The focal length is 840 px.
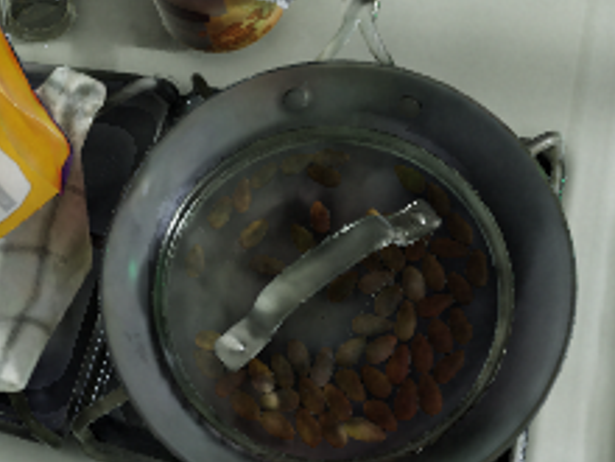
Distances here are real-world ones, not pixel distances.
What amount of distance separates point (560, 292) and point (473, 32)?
19.3cm

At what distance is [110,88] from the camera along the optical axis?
0.51 meters

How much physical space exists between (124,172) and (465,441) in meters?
0.26

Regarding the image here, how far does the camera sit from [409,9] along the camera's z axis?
0.51m

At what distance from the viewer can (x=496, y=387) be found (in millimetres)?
376

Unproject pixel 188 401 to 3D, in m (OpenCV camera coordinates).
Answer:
(-0.055, 0.077, 0.380)

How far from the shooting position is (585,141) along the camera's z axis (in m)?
0.47

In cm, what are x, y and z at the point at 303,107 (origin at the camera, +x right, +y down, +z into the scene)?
(-0.3, -6.2, 42.3)

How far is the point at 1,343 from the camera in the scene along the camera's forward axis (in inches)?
16.02

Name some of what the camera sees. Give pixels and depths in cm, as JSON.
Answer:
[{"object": "grey frying pan", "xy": [191, 144], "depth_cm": 41.2}, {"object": "spice jar", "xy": [34, 7], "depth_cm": 49.0}, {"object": "clear glass lid", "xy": [300, 351], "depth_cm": 37.8}]

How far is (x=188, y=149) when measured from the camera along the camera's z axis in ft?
1.35

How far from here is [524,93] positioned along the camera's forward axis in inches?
18.95

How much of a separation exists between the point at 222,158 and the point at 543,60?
0.641 ft

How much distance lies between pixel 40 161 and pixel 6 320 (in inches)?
3.38

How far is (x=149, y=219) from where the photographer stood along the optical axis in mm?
407
